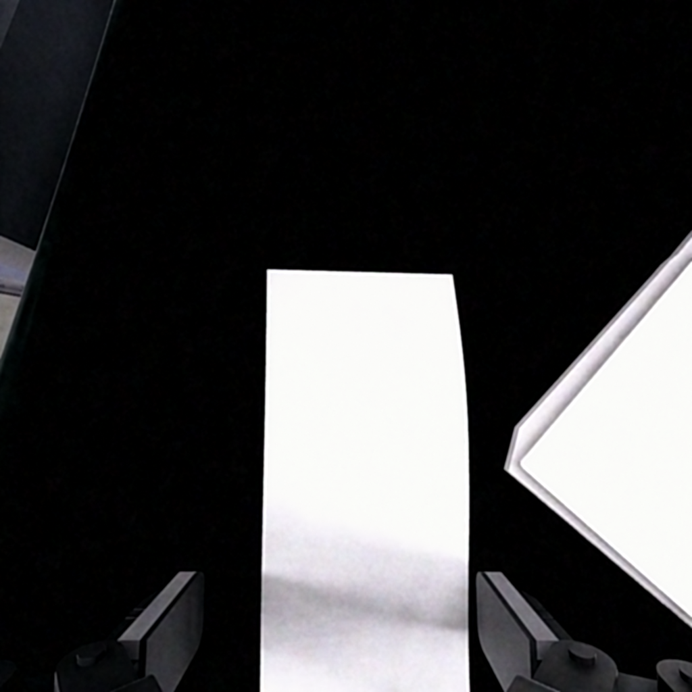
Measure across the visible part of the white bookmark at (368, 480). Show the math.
True size ≈ 6.8 cm
Edge pixels: (263, 480), (468, 480)
Size in the image = 468 - 263 = 205 px
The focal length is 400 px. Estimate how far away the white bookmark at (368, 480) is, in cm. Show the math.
Depth = focal length · true size / size in the image = 400 · 6.8 / 205 = 13.3 cm
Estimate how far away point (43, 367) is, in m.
0.14
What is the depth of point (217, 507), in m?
0.14
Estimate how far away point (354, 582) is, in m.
0.13
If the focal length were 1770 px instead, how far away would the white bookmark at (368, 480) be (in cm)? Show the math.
Depth = focal length · true size / size in the image = 1770 · 6.8 / 205 = 58.7 cm
